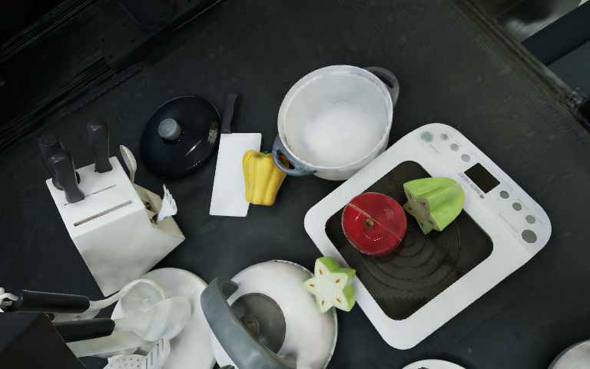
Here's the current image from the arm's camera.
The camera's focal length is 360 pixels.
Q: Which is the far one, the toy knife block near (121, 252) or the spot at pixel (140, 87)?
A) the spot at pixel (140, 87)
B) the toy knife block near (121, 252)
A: A
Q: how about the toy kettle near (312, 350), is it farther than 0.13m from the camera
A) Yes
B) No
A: A
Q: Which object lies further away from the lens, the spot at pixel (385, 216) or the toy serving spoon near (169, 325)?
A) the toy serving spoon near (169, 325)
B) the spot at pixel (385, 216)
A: A
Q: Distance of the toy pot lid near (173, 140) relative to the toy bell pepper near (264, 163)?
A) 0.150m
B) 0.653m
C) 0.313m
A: A
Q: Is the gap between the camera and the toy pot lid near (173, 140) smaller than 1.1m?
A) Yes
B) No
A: A
